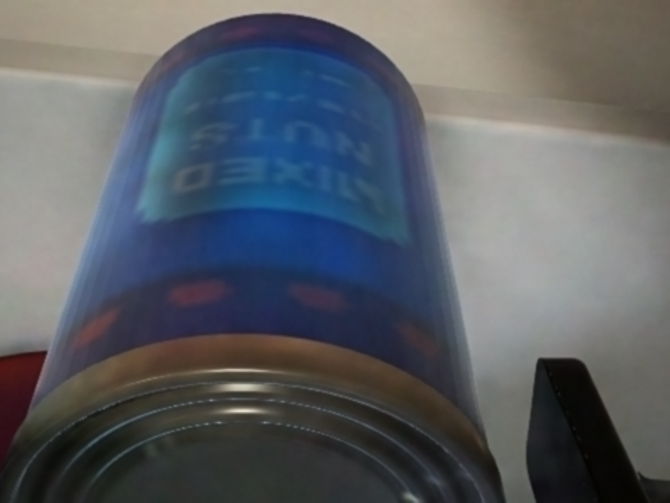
The fingertips would draw level with the point at (64, 273) after a forward move of 8.6 centimetres.
Along where the gripper points, the separation between its tips and the blue cylindrical container at (267, 158) is 1.0 centimetres.
Compared with the fingertips, the point at (64, 273) sits off to the side by 5.6 centimetres to the left.
